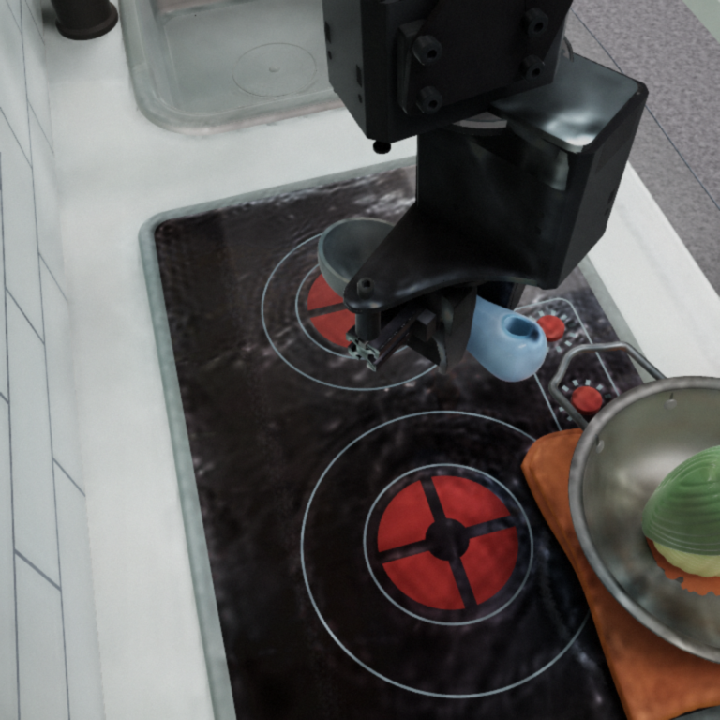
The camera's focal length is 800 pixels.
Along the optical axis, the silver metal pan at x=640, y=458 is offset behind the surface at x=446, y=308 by 6.8 centimetres.
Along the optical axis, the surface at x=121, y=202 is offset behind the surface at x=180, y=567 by 10.3 centimetres.
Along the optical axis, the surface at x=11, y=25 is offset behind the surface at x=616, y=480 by 10.8 centimetres.
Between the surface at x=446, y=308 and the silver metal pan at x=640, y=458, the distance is 11.5 centimetres.
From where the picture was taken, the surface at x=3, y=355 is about 25.6 centimetres away.
